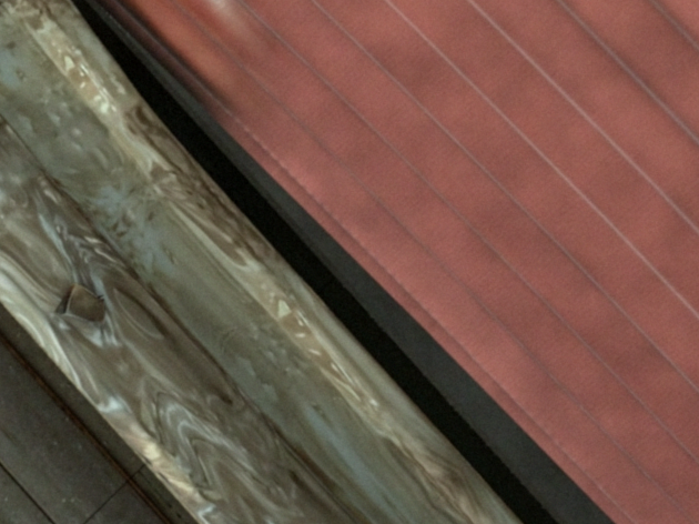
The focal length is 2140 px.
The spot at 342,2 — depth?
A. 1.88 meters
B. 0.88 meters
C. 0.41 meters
A. 1.88 meters
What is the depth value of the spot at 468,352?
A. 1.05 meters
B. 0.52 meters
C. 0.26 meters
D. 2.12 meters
D. 2.12 meters
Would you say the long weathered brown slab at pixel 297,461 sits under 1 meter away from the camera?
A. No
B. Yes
A. No
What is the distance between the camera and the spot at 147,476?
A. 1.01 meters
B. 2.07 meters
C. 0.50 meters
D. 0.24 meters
B. 2.07 meters
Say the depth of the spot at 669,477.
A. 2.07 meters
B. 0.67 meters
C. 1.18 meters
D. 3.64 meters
A. 2.07 meters
